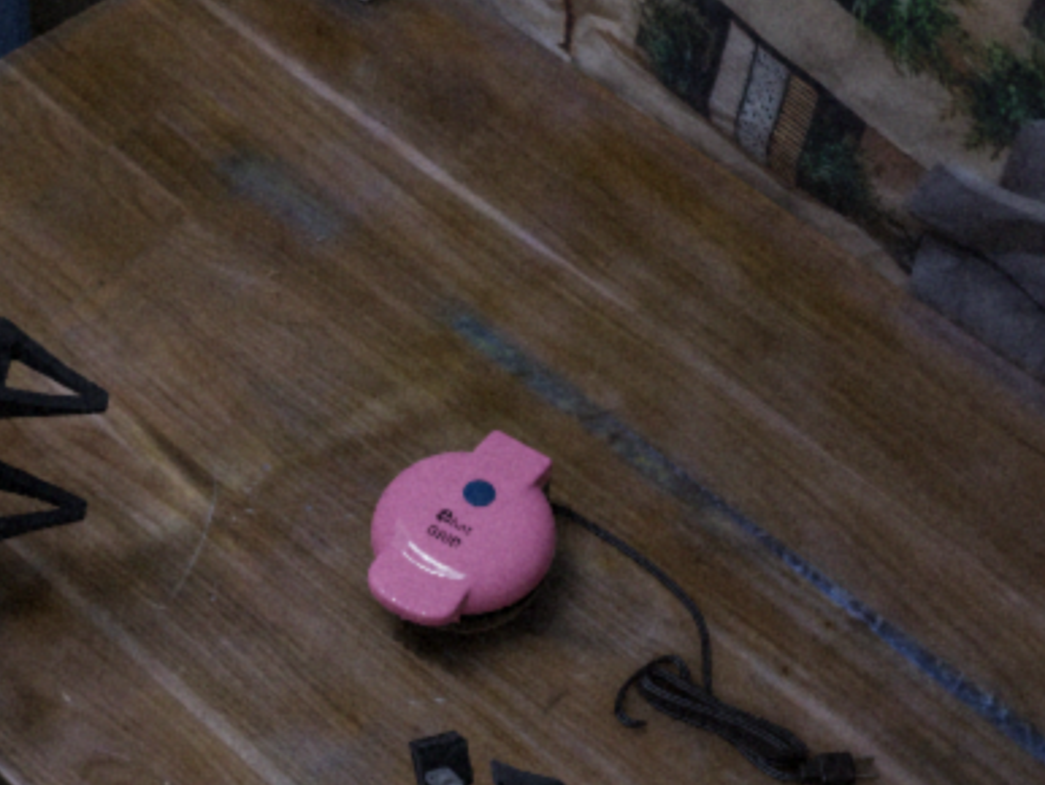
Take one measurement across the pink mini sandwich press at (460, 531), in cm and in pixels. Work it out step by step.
Real size ≈ 12.0 cm
Edges: (370, 531), (554, 531)
Apparent size = 554 - 370 = 184 px
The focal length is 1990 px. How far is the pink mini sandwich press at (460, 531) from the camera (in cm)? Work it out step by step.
Distance from the camera = focal length · real size / apparent size = 1990 · 12.0 / 184 = 129.8 cm
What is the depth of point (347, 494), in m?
1.39
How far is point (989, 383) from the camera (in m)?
1.51
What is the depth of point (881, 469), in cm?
144.7
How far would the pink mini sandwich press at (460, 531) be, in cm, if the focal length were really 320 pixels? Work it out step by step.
Distance from the camera = focal length · real size / apparent size = 320 · 12.0 / 184 = 20.9 cm
